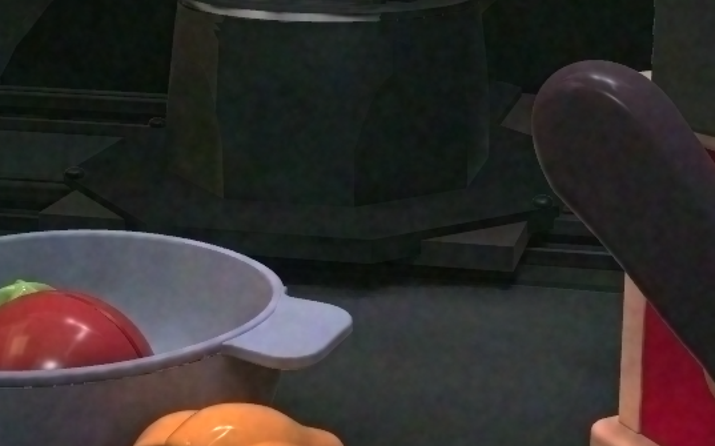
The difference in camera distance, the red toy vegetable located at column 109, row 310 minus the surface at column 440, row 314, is -6.3 in.
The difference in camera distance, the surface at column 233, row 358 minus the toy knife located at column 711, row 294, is 8.4 in.
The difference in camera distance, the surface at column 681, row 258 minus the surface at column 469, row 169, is -18.0 in.
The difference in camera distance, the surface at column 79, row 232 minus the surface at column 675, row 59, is 5.2 in.
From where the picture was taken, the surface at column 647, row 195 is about 6.9 in away.
